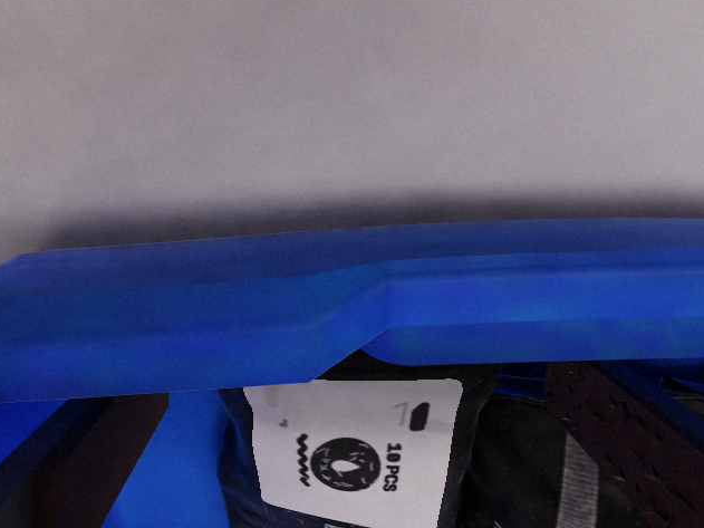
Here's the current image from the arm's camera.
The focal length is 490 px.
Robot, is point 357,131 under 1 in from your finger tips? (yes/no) No
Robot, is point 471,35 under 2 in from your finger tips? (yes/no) No
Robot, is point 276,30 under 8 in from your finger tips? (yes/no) Yes
